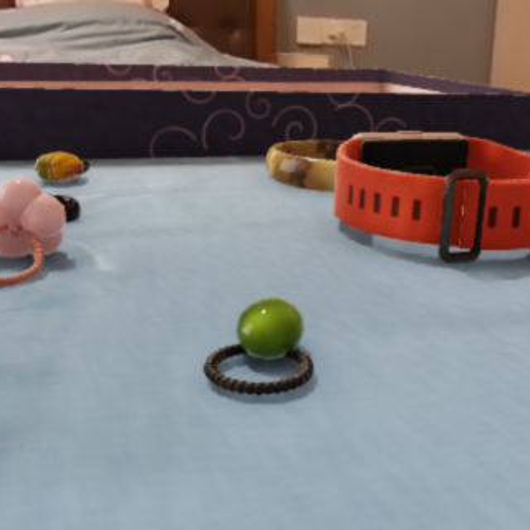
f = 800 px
The physical width of the green stone ring seen at column 272, row 320 comes out to 1.9 cm.
Between the orange smartwatch seen at column 423, row 196 and the green stone ring seen at column 272, row 320, the one more in the foreground is the green stone ring.
The range from the camera to the orange ring seen at column 62, row 169 is 28.4 cm.
